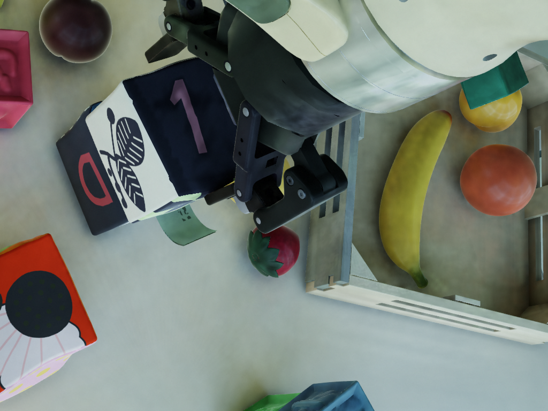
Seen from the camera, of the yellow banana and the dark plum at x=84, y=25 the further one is the yellow banana.
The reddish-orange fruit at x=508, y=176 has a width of 7.1 centimeters.
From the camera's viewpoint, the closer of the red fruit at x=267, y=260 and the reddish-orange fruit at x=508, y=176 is the red fruit.
